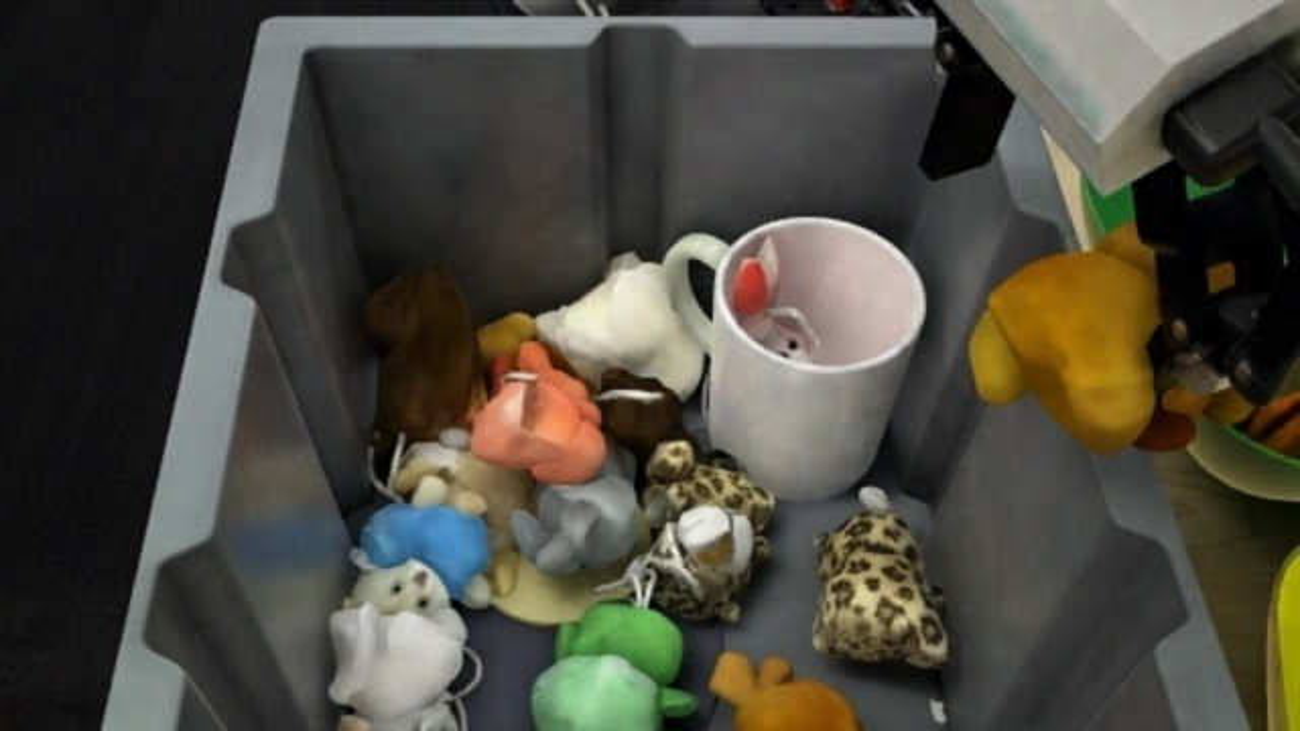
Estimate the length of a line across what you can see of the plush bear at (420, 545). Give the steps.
Real size ≈ 4.8 cm
Edges: (359, 540), (489, 552)
Size in the image = √((489 - 359)² + (552 - 540)²) = 131 px
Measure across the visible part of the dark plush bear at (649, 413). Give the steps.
Real size ≈ 3.1 cm
Edges: (607, 432), (680, 400)
Size in the image = √((680 - 607)² + (432 - 400)²) = 80 px
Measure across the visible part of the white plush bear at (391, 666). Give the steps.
Real size ≈ 4.2 cm
Edges: (337, 666), (461, 666)
Size in the image = 461 - 337 = 124 px
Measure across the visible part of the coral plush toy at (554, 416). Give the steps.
Real size ≈ 4.0 cm
Edges: (496, 397), (601, 432)
Size in the image = √((601 - 496)² + (432 - 397)²) = 111 px
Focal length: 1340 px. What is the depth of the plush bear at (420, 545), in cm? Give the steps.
Distance = focal length × real size / size in the image = 1340 × 4.8 / 131 = 49.1 cm
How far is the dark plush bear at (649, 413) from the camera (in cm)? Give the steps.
Distance = focal length × real size / size in the image = 1340 × 3.1 / 80 = 51.9 cm
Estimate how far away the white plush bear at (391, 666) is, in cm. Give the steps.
Distance = focal length × real size / size in the image = 1340 × 4.2 / 124 = 45.4 cm
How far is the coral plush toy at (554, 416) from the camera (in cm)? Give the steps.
Distance = focal length × real size / size in the image = 1340 × 4.0 / 111 = 48.3 cm
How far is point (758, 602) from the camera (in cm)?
51.2
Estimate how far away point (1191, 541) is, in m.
0.553
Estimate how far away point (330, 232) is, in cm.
49.0
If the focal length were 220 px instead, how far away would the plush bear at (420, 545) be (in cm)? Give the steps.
Distance = focal length × real size / size in the image = 220 × 4.8 / 131 = 8.1 cm
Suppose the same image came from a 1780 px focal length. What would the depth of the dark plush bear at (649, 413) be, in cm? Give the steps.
Distance = focal length × real size / size in the image = 1780 × 3.1 / 80 = 69.0 cm
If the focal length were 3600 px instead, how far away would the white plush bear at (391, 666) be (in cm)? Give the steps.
Distance = focal length × real size / size in the image = 3600 × 4.2 / 124 = 121.9 cm
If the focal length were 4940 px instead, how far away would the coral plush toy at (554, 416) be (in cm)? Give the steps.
Distance = focal length × real size / size in the image = 4940 × 4.0 / 111 = 178.0 cm
